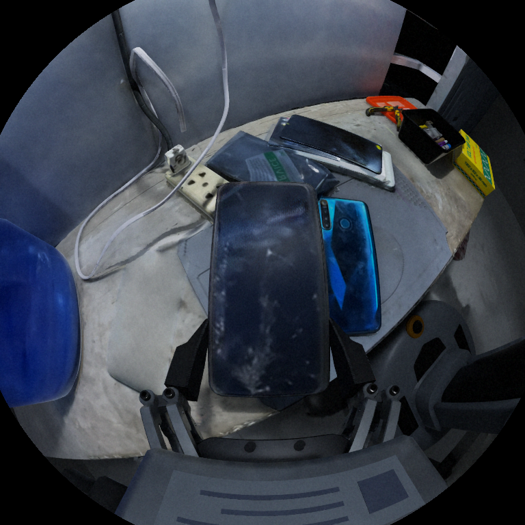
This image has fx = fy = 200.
if the hand moves 10 centimetres straight ahead, does it still fall short of the white power cord at column 124, row 227
Answer yes or no.
No
how much sideways and how much vertical for the gripper to target the white box tray at column 357, row 167
Report lengths in cm. Reply in plain English.
Jog 12.5 centimetres to the right and 10.4 centimetres up.
what depth is the black tool case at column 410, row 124 at
Report lengths in cm. Reply in plain English.
That's 23.3 centimetres.
Is 20 centimetres more than the distance from the fingertips to the black cable? Answer yes or no.
No
sideways and vertical correction to aim the gripper at the white power cord at column 124, row 227, in cm? Reply in plain English.
Move 15.6 centimetres to the left and 5.0 centimetres up.
In which lateral direction, left or right, does the black tool case sit relative to the gripper? Reply in plain English.
Right, that's it.
Which direction, up or down in its own view, must the hand go to point right at the black tool case? Reply in plain English.
Shift up, then it points at the black tool case.
